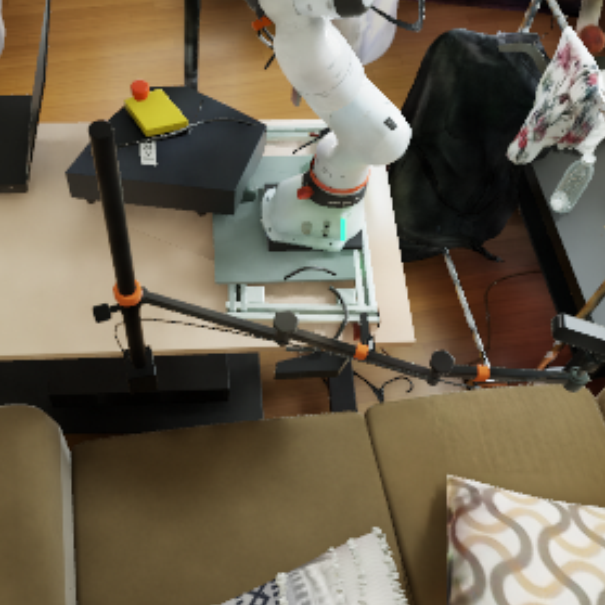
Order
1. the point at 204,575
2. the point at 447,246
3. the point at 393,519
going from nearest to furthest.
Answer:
1. the point at 204,575
2. the point at 393,519
3. the point at 447,246

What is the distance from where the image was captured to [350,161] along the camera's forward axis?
1.61 metres

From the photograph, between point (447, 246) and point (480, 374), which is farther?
point (447, 246)

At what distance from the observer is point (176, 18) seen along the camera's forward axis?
321.2 cm

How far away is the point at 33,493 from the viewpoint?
1.58 m

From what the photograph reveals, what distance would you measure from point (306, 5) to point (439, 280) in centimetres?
156.7

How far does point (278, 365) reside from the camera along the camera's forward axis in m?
1.75

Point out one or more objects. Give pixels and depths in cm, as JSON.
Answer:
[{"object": "patterned cushion", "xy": [569, 575], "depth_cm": 171.4}, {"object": "white floral cloth", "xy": [577, 79], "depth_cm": 203.5}]

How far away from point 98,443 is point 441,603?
81.5 cm

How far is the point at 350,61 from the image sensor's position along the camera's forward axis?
1.39 meters

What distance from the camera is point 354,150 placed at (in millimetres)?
1558

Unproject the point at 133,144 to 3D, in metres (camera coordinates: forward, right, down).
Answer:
(1.753, -0.353, -0.329)

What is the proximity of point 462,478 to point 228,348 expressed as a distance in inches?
24.48

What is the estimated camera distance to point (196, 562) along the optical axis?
1801 millimetres

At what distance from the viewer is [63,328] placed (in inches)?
68.33

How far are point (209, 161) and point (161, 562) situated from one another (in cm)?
85.5

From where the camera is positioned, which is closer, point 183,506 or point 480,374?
point 480,374

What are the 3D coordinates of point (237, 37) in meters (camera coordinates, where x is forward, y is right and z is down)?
(3.188, -0.248, -0.986)
